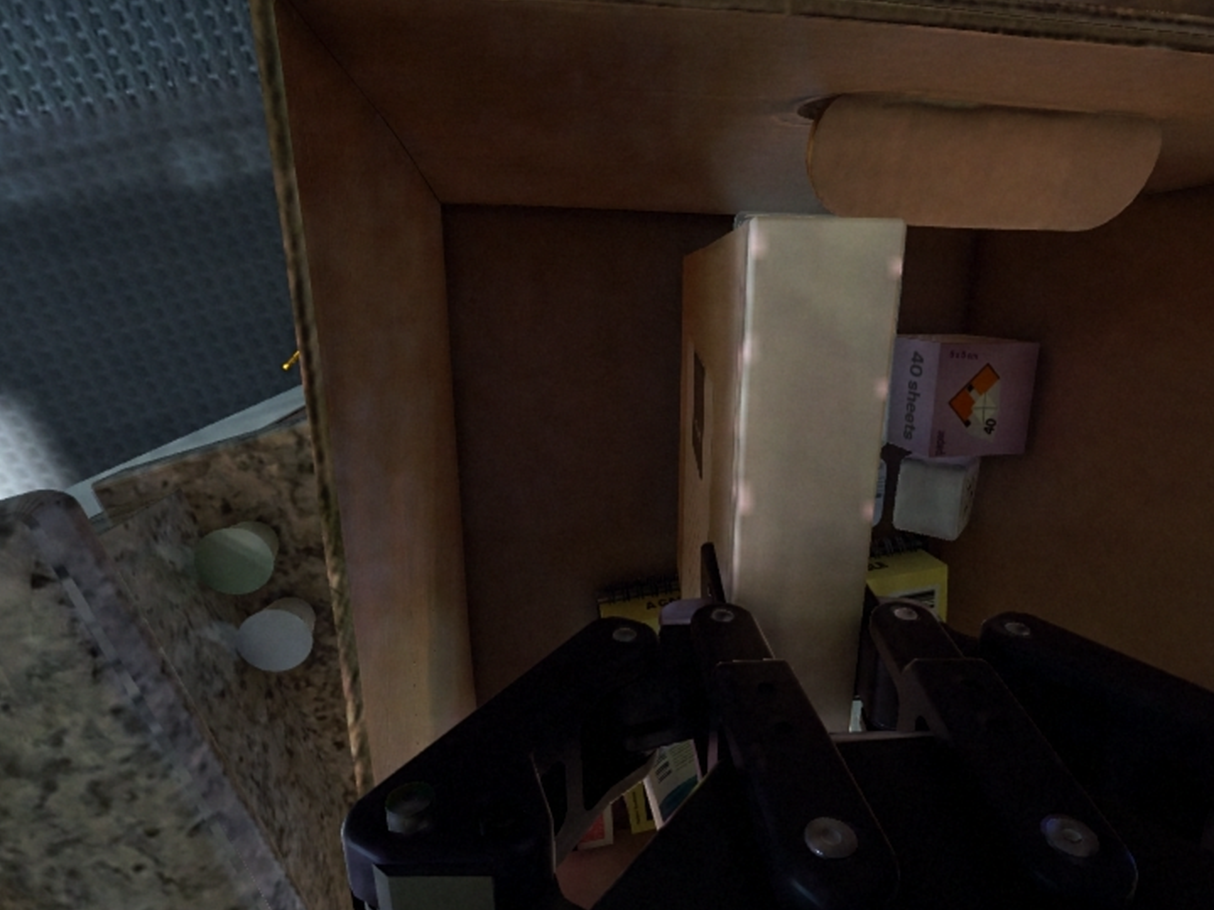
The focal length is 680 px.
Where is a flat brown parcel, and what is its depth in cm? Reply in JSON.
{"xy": [760, 296], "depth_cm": 11.2}
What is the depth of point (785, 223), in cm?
10.8
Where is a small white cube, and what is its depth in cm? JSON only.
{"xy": [931, 502], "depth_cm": 38.5}
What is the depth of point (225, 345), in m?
1.063
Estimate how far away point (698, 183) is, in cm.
27.5
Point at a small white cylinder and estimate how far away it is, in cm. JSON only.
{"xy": [276, 635], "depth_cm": 34.1}
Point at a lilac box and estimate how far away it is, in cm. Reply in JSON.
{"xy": [995, 392], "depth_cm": 35.9}
